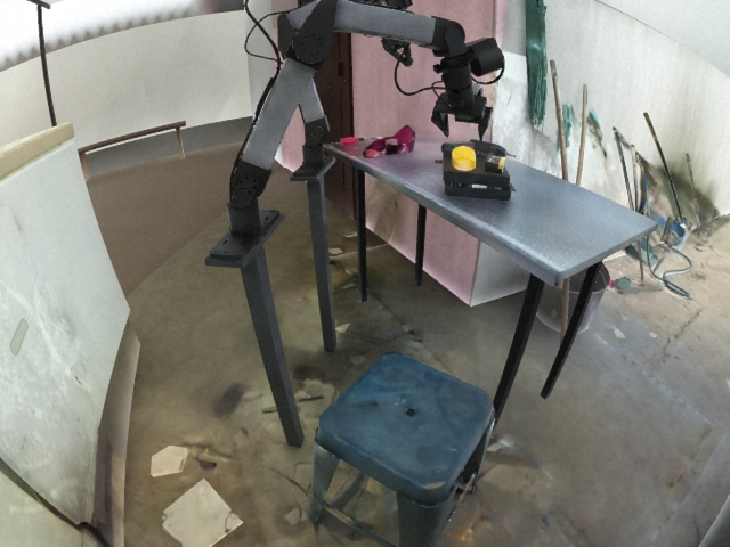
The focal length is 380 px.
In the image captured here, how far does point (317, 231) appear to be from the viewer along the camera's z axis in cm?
119.1

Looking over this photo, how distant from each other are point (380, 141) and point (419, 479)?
3.460 ft

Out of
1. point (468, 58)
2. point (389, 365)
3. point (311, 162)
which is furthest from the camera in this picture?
point (311, 162)

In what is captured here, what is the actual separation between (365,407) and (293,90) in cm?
59.4

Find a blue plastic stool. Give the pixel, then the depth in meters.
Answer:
(407, 452), 0.611 meters

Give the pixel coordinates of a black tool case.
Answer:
[452,173]

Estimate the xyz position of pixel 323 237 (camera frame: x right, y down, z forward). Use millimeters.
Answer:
(-134, -115, 1199)

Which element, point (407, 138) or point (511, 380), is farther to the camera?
point (407, 138)

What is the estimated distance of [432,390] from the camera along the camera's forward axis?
0.74 m

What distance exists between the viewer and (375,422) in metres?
0.67

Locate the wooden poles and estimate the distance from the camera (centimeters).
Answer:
(559, 115), 125.9 centimeters

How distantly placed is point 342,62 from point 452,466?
7.616ft

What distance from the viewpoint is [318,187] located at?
1.11 m

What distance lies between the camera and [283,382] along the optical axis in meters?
0.92

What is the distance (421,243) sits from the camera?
1773mm

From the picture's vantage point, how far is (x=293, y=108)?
23.35 inches

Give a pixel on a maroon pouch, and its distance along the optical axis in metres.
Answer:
(400, 145), 1.250 metres

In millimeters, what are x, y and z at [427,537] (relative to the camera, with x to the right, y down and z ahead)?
(123, 522, 610)

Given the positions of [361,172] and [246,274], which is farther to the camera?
[361,172]

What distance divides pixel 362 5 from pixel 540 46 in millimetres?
1022

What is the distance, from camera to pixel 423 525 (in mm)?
584
